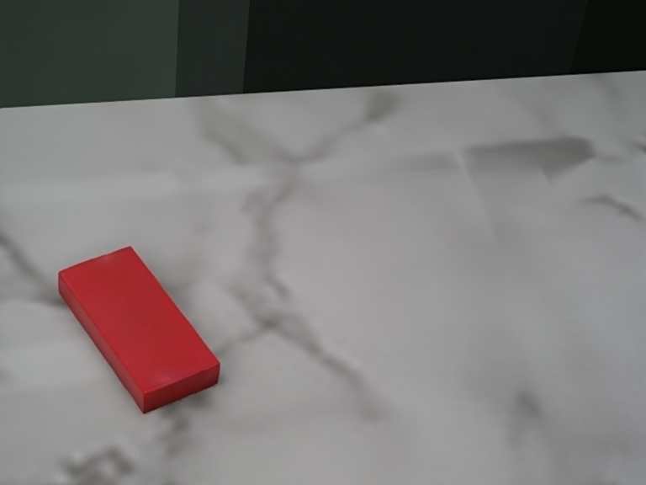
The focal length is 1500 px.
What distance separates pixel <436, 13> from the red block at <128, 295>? Approx. 27.9 centimeters.
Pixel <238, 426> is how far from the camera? Approx. 33.1 centimeters.
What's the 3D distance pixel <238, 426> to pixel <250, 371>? Approx. 1.6 centimeters.
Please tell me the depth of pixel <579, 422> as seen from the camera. Approx. 34.1 centimeters.
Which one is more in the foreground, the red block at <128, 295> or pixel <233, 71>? The red block at <128, 295>.
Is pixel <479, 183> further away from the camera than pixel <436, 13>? No.
